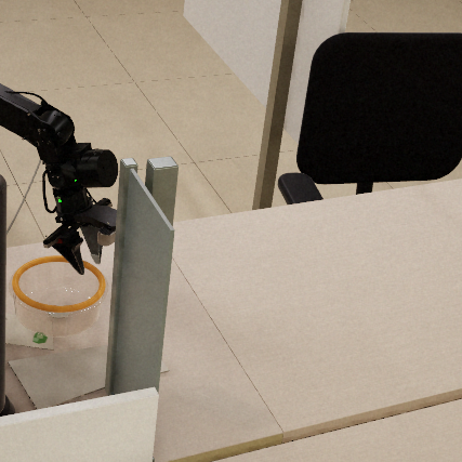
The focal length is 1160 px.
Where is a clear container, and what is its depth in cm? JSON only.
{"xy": [63, 287], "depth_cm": 203.5}
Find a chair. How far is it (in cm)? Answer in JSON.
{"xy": [361, 114], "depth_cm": 283.1}
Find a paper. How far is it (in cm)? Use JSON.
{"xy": [74, 375], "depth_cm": 184.7}
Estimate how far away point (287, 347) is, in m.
1.98
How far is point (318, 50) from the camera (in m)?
2.72
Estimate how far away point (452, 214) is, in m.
2.42
